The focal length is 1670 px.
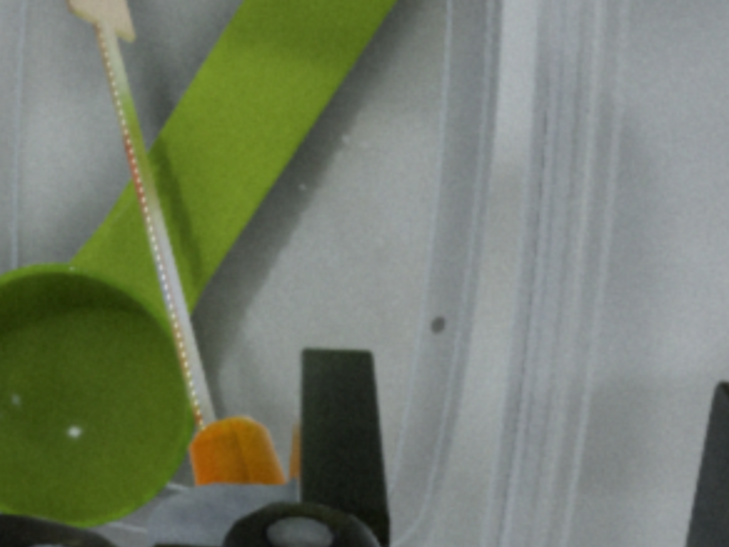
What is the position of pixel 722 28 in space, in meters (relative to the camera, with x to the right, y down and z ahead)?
(0.051, -0.035, 0.240)

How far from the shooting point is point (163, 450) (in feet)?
0.855

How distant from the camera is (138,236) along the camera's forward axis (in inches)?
9.72

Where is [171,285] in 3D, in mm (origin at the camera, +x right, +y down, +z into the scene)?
(-25, 2, 218)

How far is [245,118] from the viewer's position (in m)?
0.243

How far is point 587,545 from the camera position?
10.58 inches

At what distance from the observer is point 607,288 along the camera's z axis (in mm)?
255

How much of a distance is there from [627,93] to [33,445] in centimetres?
10.8

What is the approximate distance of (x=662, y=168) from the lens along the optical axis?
0.248 metres

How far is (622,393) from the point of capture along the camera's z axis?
0.853 feet

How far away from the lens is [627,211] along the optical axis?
251mm

